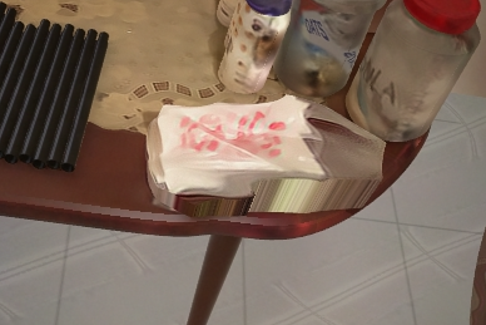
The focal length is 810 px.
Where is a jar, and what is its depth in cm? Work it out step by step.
Pixel: (402, 85)
Endpoints: (367, 51), (450, 91)
Span in pixels = √((450 - 367)² + (91 - 51)²) = 92 px
Physical span ≈ 11.9 cm
Distance from the camera = focal length × physical span / span in pixels = 810 × 11.9 / 92 = 104.8 cm
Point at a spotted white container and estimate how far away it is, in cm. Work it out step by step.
Pixel: (256, 49)
Endpoints: (229, 38), (275, 55)
Span in pixels = √((275 - 229)² + (55 - 38)²) = 49 px
Physical span ≈ 6.4 cm
Distance from the camera = focal length × physical span / span in pixels = 810 × 6.4 / 49 = 105.8 cm
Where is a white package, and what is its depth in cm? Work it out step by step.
Pixel: (268, 170)
Endpoints: (146, 162), (384, 149)
Span in pixels = √((384 - 146)² + (162 - 149)²) = 238 px
Physical span ≈ 29.3 cm
Distance from the camera = focal length × physical span / span in pixels = 810 × 29.3 / 238 = 99.7 cm
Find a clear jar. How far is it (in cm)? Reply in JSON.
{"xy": [303, 52], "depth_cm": 106.5}
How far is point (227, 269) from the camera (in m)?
1.345
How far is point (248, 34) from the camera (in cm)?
102.8
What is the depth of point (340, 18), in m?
1.012
